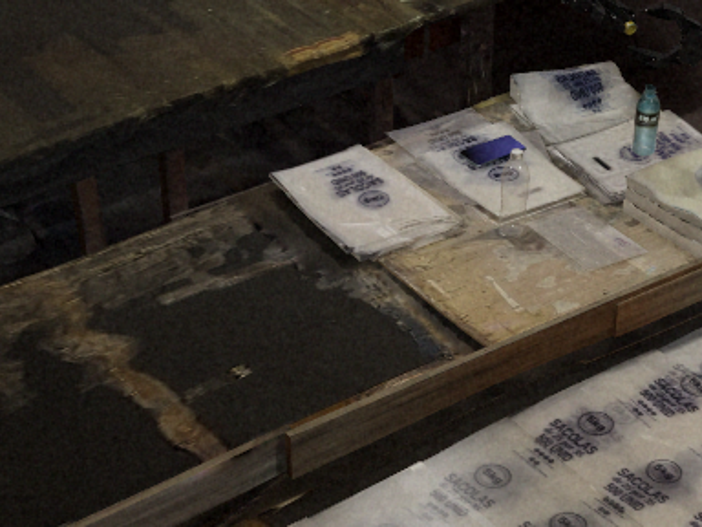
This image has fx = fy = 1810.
> State how much farther from the camera point (565, 118) is than point (551, 454).
1.06 m
> What's the depth of the flat clear plastic packet at (600, 244) in this frame?
4.08 m
> Tell me the distance from the viewpoint to point (584, 119).
4.55 m
> What's the distance to point (598, 451) from the camera position?
3.50 m
